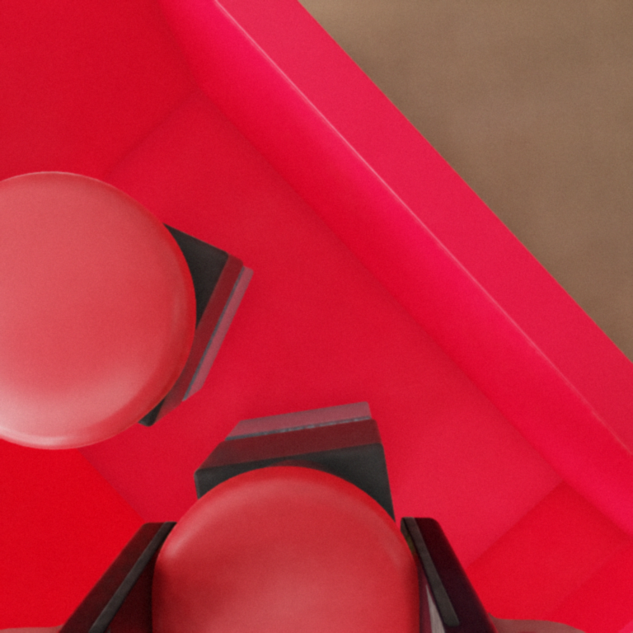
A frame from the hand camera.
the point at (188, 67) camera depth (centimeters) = 13.5
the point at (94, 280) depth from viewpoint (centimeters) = 7.6
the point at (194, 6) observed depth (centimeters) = 8.6
